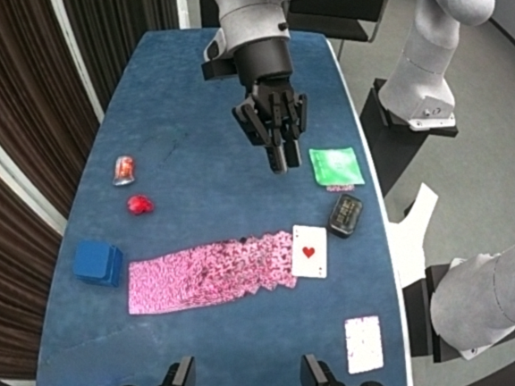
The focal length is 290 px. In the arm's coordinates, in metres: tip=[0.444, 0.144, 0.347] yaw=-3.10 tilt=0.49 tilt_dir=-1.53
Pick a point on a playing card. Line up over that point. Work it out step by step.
Playing card: pixel (314, 238)
Going straight down, the gripper lands at: (243, 358)
Gap right in the picture ≈ 0.119 m
Gap up in the picture ≈ 0.190 m
Picture right, in the arm's axes = (cos(yaw), sin(yaw)) = (cos(-3.10), sin(-3.10)) = (-0.999, -0.042)
Picture up, in the arm's axes = (-sin(yaw), cos(yaw)) = (0.042, -0.999)
Move = gap right × picture right + gap up × picture up = 0.119 × (-0.999, -0.042) + 0.190 × (0.042, -0.999) = (-0.111, -0.195) m
New position = tip + move = (0.444, 0.144) + (-0.111, -0.195) = (0.333, -0.051) m
Distance to move = √((-0.111)² + (-0.195)²) = 0.224 m
Lined up to begin with (within 0.02 m)? 0.224 ≥ 0.02, so no
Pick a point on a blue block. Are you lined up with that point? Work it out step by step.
Blue block: pixel (97, 256)
Going straight down, the gripper lands at: (243, 358)
Gap right in the picture ≈ -0.220 m
Gap up in the picture ≈ 0.133 m
Picture right, in the arm's axes = (cos(yaw), sin(yaw)) = (cos(-3.10), sin(-3.10)) = (-0.999, -0.042)
Picture up, in the arm's axes = (-sin(yaw), cos(yaw)) = (0.042, -0.999)
Move = gap right × picture right + gap up × picture up = -0.220 × (-0.999, -0.042) + 0.133 × (0.042, -0.999) = (0.225, -0.124) m
New position = tip + move = (0.444, 0.144) + (0.225, -0.124) = (0.669, 0.020) m
Distance to move = √(0.225² + (-0.124)²) = 0.257 m
Lined up (within 0.02 m)? 0.257 ≥ 0.02, so no
